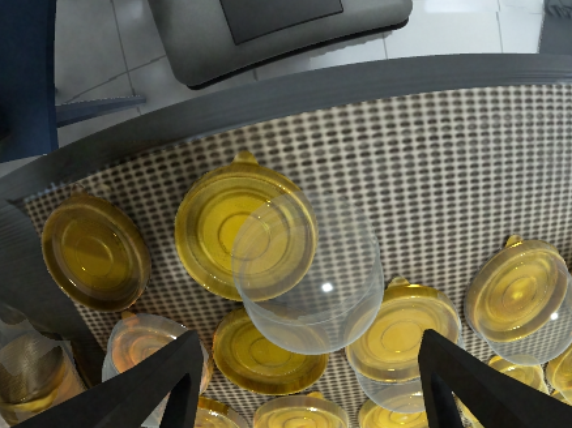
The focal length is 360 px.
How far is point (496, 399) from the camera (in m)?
0.07
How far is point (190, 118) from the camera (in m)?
0.14
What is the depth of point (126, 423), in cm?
6.3
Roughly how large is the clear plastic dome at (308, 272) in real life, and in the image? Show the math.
Actual size ≈ 6.5 cm
Opposite edges: (289, 194), (328, 352)
Apparent size = √((328 − 289)² + (352 − 194)²) = 163 px
